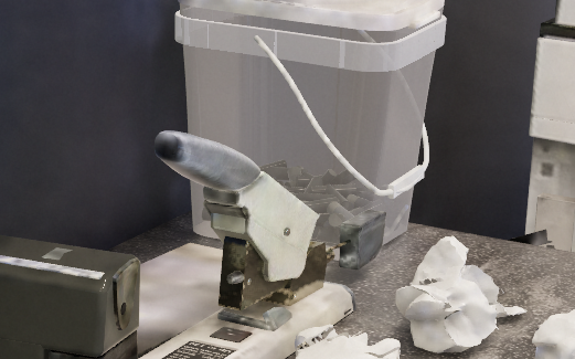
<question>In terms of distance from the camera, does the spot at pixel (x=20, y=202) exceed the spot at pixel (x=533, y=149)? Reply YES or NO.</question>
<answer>NO</answer>
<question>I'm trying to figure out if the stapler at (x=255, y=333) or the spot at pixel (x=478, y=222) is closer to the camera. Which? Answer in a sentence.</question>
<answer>Of the stapler at (x=255, y=333) and the spot at pixel (x=478, y=222), nearest the camera position is the stapler at (x=255, y=333).</answer>
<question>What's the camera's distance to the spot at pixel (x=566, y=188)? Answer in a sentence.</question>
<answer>The spot at pixel (x=566, y=188) lies at roughly 224cm from the camera.</answer>
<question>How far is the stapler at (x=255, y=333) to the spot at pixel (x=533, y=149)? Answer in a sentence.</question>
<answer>The actual distance between the stapler at (x=255, y=333) and the spot at pixel (x=533, y=149) is close to 81cm.</answer>
